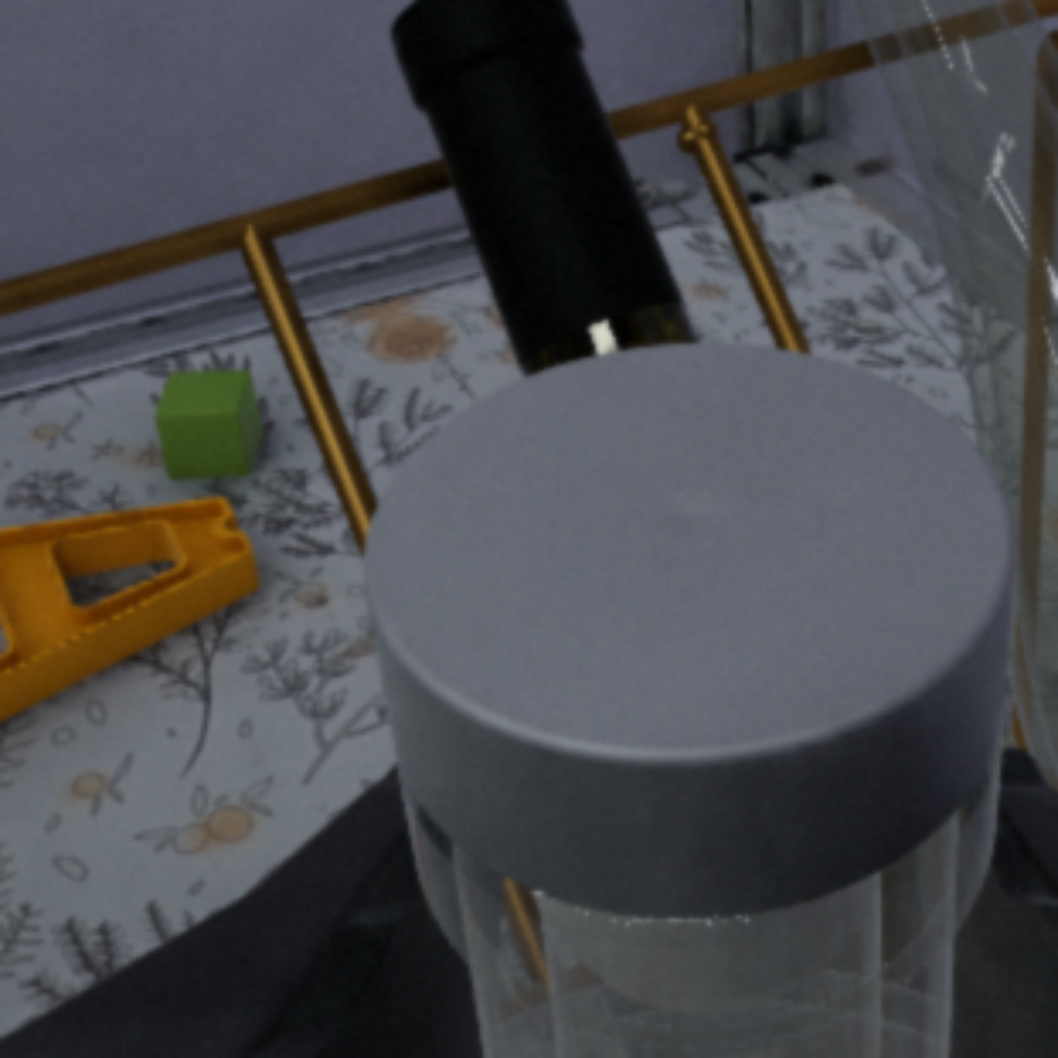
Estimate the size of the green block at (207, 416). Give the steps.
Physical span ≈ 3.4 cm
Opposite edges: (207, 370), (207, 478)
Apparent span = 478 − 370 = 108 px
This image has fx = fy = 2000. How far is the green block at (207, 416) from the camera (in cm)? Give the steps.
Distance from the camera = focal length × physical span / apparent span = 2000 × 3.4 / 108 = 63.0 cm
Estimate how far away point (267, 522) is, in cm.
61.3
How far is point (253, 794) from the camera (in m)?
0.516
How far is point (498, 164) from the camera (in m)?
0.316
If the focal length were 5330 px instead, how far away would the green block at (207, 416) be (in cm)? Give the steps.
Distance from the camera = focal length × physical span / apparent span = 5330 × 3.4 / 108 = 167.8 cm
